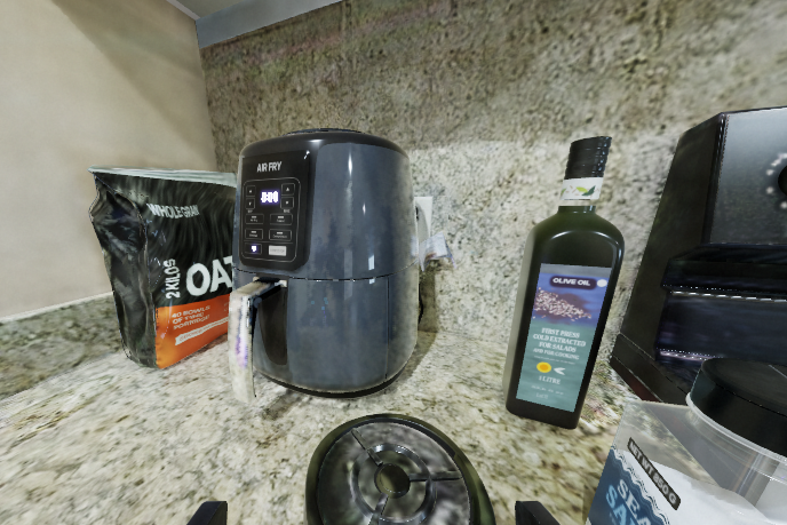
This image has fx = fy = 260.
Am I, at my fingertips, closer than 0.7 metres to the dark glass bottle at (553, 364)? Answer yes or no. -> yes
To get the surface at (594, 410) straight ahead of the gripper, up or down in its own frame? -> down
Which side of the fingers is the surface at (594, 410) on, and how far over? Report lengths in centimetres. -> right 29.5 centimetres
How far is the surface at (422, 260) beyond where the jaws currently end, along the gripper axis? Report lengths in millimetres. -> about 369 millimetres
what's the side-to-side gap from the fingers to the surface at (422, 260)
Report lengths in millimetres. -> right 116 millimetres
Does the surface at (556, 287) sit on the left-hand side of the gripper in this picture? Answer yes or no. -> no
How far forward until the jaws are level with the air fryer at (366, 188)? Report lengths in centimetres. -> about 17.6 centimetres
